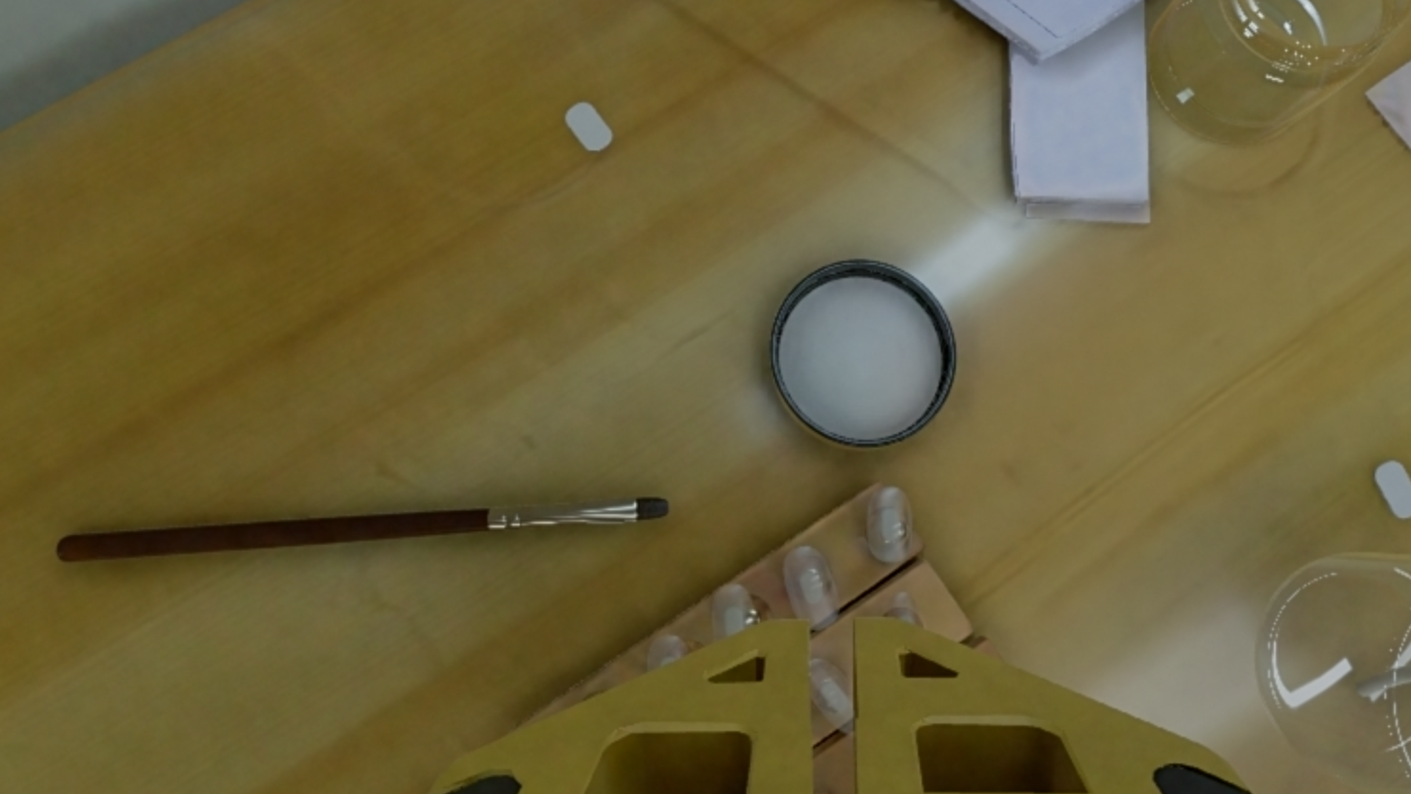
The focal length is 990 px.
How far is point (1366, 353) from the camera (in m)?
0.276
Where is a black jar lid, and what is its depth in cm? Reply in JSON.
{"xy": [888, 360], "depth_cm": 26.8}
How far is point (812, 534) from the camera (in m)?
0.253
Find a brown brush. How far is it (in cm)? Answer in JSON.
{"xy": [328, 532], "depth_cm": 25.1}
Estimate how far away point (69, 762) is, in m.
0.246
